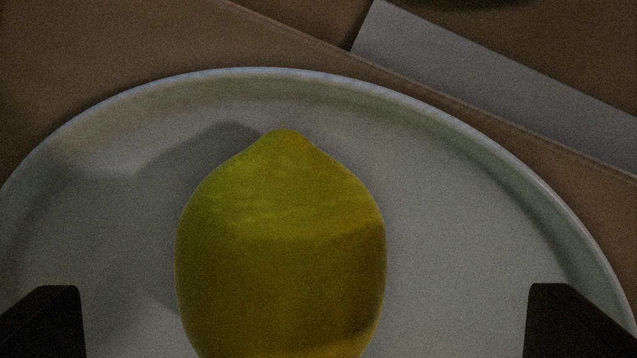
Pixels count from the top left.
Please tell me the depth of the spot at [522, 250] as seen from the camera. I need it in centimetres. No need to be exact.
about 16 cm
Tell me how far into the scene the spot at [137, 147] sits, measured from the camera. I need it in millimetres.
about 170 mm
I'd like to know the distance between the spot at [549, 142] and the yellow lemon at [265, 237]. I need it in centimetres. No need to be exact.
about 10 cm
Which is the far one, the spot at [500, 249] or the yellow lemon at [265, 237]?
the spot at [500, 249]
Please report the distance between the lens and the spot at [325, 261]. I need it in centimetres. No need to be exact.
about 11 cm
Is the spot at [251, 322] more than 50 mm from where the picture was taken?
yes
